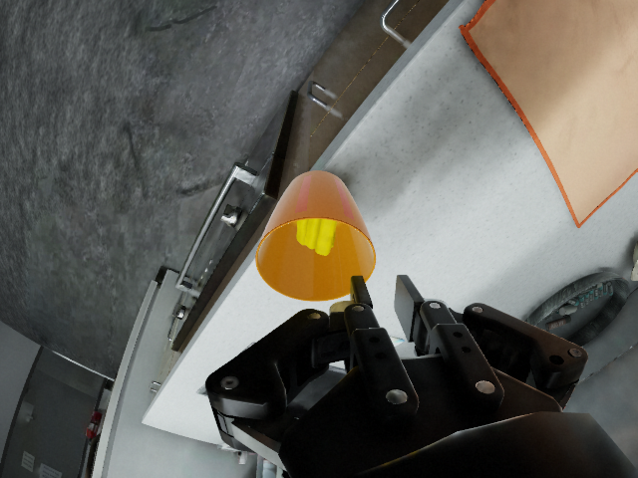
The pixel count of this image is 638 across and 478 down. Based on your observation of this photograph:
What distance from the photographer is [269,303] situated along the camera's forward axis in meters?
0.36

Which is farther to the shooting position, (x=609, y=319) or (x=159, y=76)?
(x=159, y=76)

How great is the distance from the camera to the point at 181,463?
3.178 ft

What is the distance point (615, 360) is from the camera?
36.7 cm

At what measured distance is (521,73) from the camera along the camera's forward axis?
176 mm

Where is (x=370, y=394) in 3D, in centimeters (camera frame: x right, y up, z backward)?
(1.3, -4.1, -7.3)

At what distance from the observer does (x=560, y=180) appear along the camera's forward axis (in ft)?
0.78

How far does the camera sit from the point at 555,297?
349 mm

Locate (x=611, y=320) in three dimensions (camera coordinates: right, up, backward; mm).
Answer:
(558, -155, -386)

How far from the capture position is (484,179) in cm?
24.4

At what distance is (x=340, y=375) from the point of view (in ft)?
1.61

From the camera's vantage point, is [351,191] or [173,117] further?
[173,117]

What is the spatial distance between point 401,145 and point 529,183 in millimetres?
140

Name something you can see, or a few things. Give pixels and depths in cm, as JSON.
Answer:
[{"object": "thin dark panel", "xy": [285, 117], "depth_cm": 66.3}, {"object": "yellow fry", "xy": [310, 240], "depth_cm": 23.8}, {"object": "brown cabinet", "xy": [348, 64], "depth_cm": 43.5}, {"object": "orange cup", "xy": [300, 281], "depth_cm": 23.3}, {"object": "shiny metal fixture", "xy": [230, 220], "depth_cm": 50.5}]

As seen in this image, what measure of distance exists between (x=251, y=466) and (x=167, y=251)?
1.17 meters

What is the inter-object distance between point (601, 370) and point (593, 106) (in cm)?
53.0

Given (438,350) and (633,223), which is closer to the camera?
(438,350)

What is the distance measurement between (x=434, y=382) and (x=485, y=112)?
0.689ft
